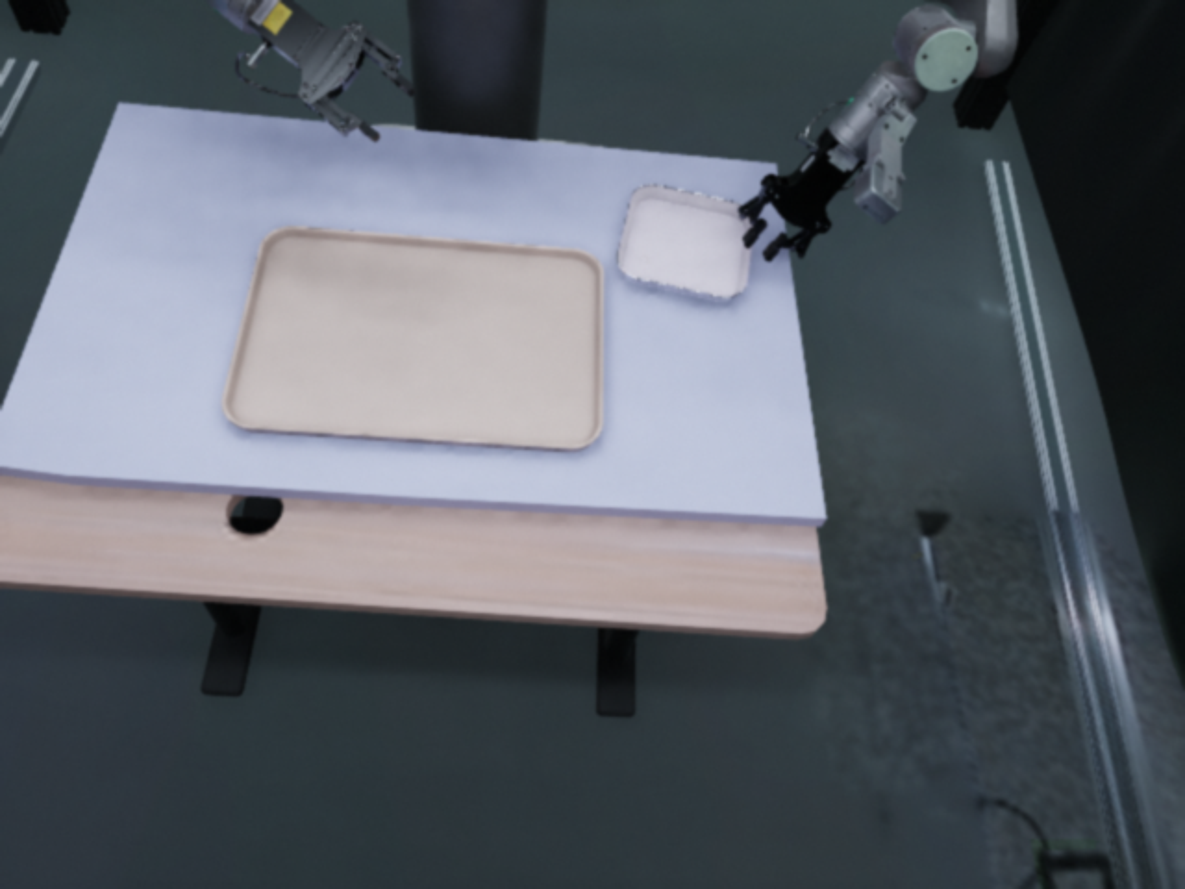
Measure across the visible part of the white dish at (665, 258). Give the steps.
Physical size ~ 15.1 cm
Endpoints: (622, 228), (751, 257)
Size in the image = sqrt((751 - 622)**2 + (257 - 228)**2) = 132 px
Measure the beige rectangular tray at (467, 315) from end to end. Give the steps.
Physical size ~ 37.8 cm
Endpoints: (239, 327), (603, 350)
Size in the image = sqrt((603 - 239)**2 + (350 - 327)**2) = 365 px
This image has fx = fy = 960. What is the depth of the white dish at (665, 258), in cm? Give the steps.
Distance from the camera = focal length * physical size / size in the image = 960 * 15.1 / 132 = 109.8 cm
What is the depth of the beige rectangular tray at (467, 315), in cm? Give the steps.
Distance from the camera = focal length * physical size / size in the image = 960 * 37.8 / 365 = 99.4 cm
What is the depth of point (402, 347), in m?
0.998
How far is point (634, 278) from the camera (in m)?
1.061
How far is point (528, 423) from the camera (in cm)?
96.7
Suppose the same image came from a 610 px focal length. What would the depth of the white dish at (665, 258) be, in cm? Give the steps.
Distance from the camera = focal length * physical size / size in the image = 610 * 15.1 / 132 = 69.8 cm
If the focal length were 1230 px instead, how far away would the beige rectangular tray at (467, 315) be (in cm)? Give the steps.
Distance from the camera = focal length * physical size / size in the image = 1230 * 37.8 / 365 = 127.4 cm
